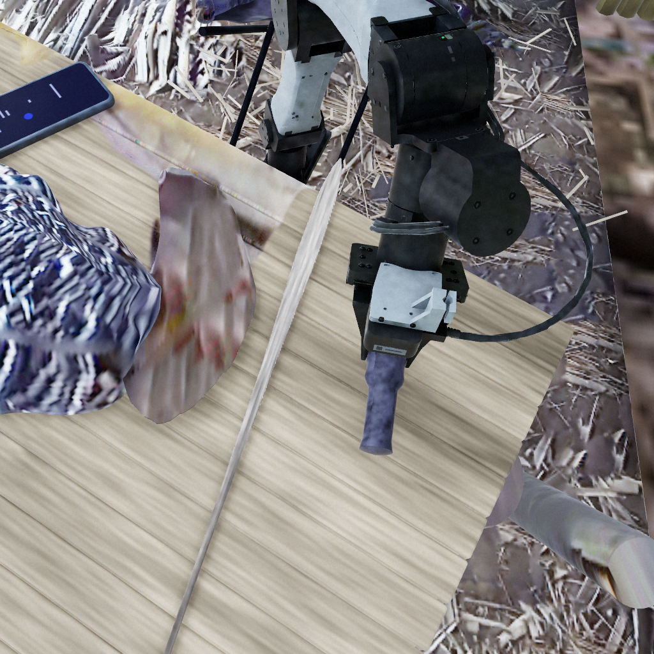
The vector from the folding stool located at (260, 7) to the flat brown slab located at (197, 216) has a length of 72.2 cm.
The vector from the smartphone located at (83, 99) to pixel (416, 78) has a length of 47.0 cm.
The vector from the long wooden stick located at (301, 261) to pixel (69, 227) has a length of 22.9 cm.
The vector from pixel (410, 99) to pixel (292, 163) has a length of 54.8 cm.
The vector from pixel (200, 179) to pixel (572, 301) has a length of 42.2 cm.
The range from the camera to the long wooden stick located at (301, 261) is 63.5 cm.
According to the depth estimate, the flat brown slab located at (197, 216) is 64.7 cm from the camera.
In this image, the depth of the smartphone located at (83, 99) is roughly 70.3 cm.
